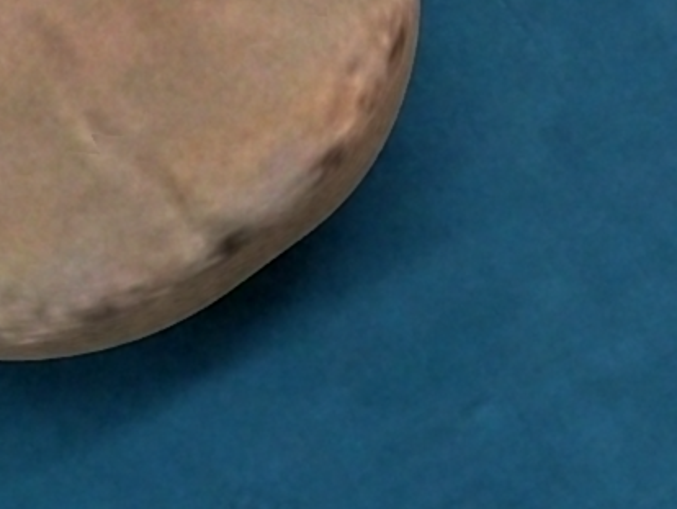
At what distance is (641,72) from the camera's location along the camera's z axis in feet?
1.406

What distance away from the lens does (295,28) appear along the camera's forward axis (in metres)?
0.309

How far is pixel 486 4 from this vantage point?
0.442 meters

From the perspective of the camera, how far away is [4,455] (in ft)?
1.276

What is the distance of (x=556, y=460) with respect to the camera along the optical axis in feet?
1.243

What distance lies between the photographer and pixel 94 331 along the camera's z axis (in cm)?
33.6

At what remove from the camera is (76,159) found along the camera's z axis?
0.303 metres

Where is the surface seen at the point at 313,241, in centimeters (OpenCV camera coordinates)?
(-0.6, -0.3, 41.0)

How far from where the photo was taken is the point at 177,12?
302 mm

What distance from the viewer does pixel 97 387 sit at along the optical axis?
396mm
